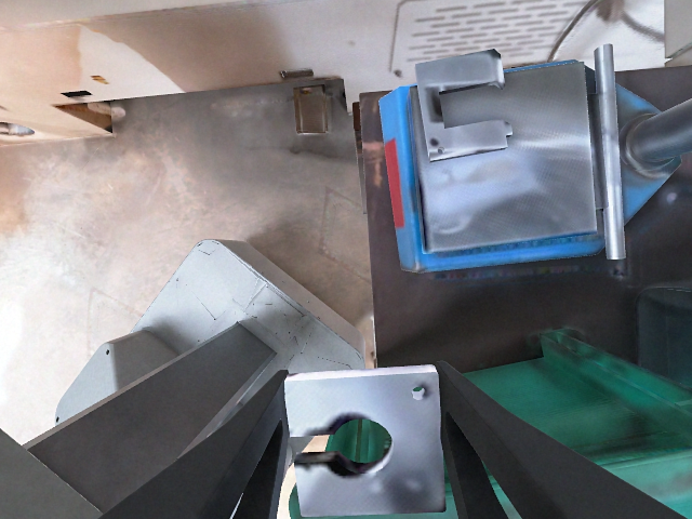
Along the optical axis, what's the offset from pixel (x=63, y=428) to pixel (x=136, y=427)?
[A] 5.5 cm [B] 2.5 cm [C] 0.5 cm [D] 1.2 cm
A
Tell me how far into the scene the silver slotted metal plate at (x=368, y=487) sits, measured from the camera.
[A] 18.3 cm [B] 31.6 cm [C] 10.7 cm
C
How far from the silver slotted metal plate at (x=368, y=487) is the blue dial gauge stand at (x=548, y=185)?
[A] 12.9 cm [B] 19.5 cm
B
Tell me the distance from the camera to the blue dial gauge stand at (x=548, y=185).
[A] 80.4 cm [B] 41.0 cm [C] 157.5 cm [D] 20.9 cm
D
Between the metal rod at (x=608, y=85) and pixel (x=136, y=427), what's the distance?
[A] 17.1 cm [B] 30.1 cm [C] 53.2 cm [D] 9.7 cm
C
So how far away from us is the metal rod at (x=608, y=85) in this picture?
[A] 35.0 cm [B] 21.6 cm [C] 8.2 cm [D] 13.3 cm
B
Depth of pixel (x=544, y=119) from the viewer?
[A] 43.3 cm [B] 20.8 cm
B
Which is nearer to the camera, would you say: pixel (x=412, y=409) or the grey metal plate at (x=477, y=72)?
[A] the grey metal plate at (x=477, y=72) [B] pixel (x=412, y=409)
B
